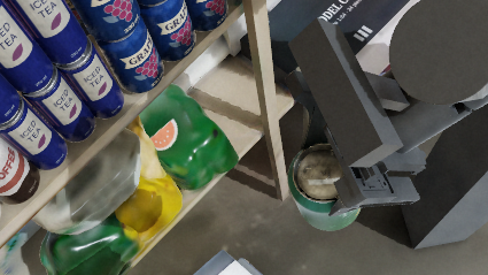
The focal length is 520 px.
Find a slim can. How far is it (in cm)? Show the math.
Location: (78, 120)
Endpoints: (46, 120), (76, 94)
Size in the image = sqrt((76 - 46)^2 + (120 - 94)^2) = 40 px
Actual size: about 5.0 cm
Depth = focal length * actual size / size in the image = 520 * 5.0 / 40 = 65.0 cm
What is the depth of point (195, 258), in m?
1.54
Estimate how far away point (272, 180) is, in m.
1.59
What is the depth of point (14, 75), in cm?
55.3
